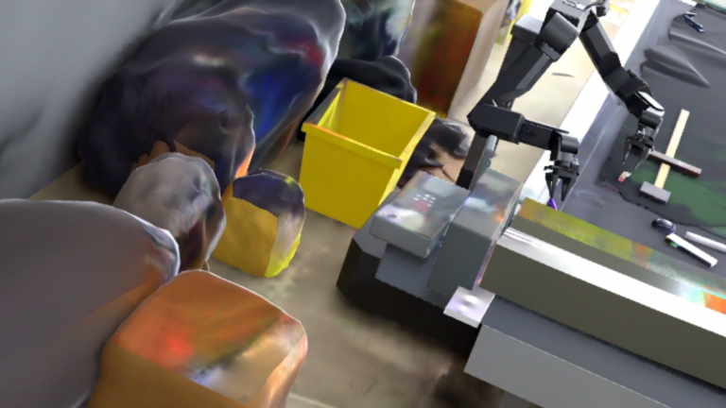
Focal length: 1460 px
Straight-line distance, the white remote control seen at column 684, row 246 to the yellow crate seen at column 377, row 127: 6.1 ft.
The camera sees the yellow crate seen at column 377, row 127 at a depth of 20.4 ft.
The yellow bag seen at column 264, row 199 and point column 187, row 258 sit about 2.0 ft from each other.
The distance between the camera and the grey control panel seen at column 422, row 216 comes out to 14.1 ft.
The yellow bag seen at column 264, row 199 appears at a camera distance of 17.2 ft.
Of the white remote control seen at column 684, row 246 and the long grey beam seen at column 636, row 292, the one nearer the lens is the long grey beam.
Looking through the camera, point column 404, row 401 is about 16.1 ft away.
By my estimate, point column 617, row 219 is 15.7 ft from the camera.
